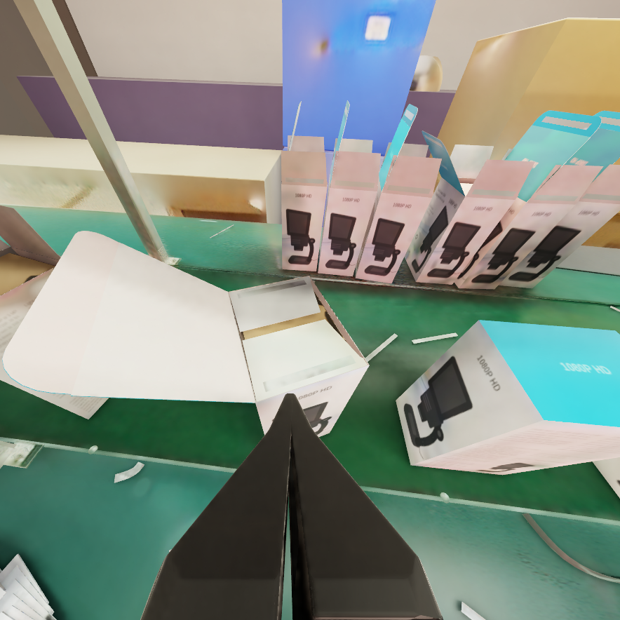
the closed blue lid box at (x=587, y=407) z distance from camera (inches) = 8
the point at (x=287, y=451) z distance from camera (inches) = 2
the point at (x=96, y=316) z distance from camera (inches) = 5
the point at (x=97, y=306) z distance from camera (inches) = 5
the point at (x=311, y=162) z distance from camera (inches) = 19
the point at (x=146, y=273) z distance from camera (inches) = 7
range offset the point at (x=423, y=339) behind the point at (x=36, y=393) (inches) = 11
